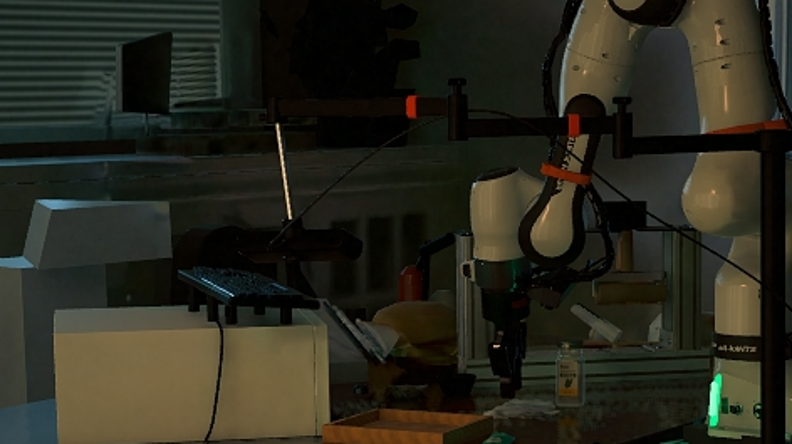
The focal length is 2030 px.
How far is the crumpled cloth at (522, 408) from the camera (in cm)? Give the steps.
True span ≈ 9.7 cm
Edge pixels: (495, 408), (555, 410)
Span in pixels = √((555 - 495)² + (410 - 408)²) = 60 px
Distance = focal length × true span / span in pixels = 2030 × 9.7 / 60 = 328.2 cm
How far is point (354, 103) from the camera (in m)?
2.494
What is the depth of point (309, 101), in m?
2.525
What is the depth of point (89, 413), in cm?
298.4
